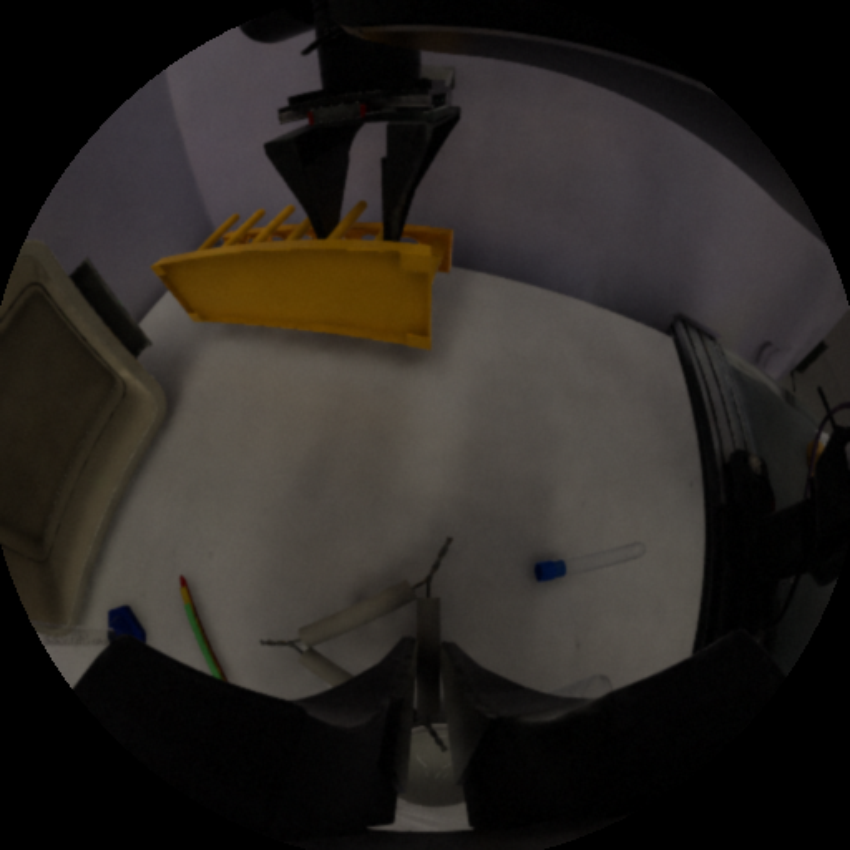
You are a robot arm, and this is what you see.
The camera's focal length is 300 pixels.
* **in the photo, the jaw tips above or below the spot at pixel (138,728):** above
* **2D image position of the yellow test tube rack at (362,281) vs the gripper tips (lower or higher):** higher
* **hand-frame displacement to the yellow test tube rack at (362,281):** 3.8 cm to the left, 14.8 cm up, 10.2 cm forward
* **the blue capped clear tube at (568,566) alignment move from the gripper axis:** 8.5 cm to the right, 1.3 cm down
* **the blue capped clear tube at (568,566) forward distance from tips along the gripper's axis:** 5.1 cm
